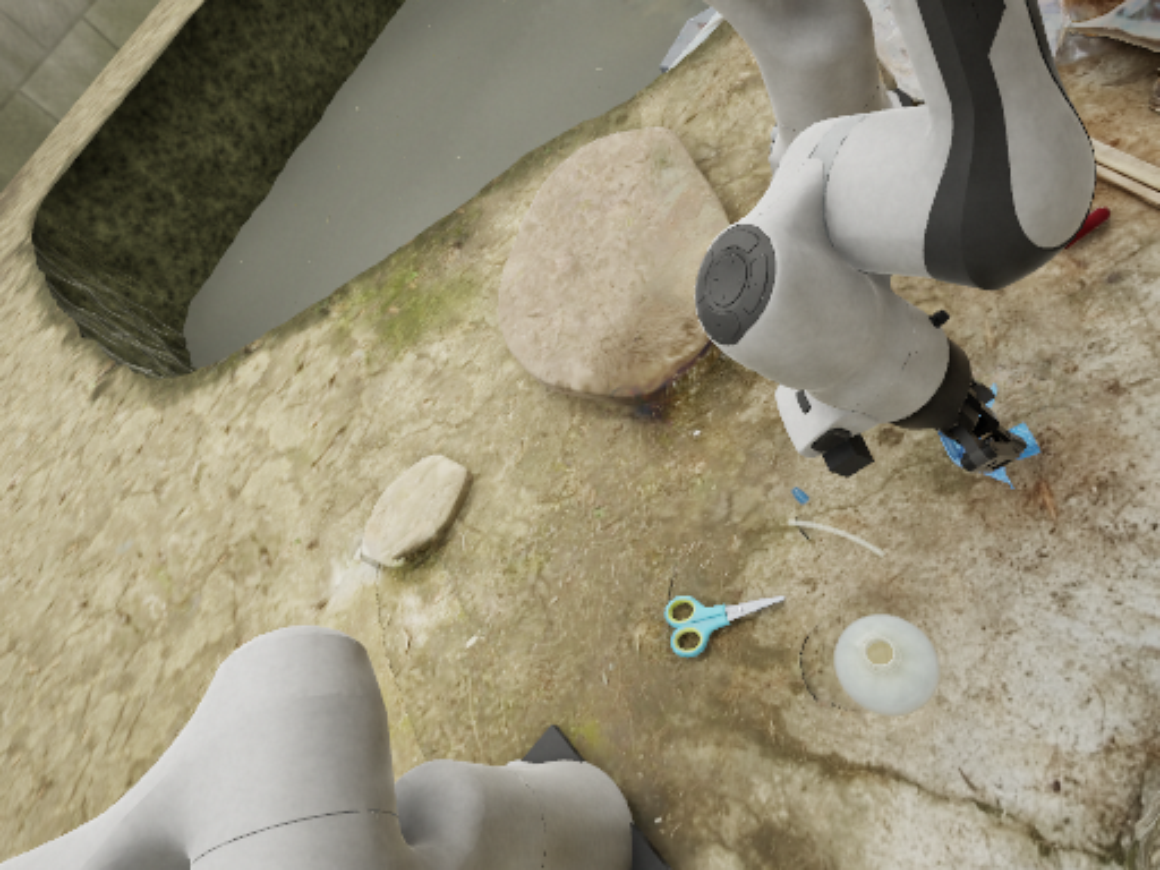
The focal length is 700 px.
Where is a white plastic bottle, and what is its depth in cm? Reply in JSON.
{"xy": [886, 674], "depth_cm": 54.6}
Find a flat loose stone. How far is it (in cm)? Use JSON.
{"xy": [440, 499], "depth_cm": 89.9}
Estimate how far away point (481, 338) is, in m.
1.053
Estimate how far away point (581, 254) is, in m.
0.972
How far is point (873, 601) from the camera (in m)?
0.642
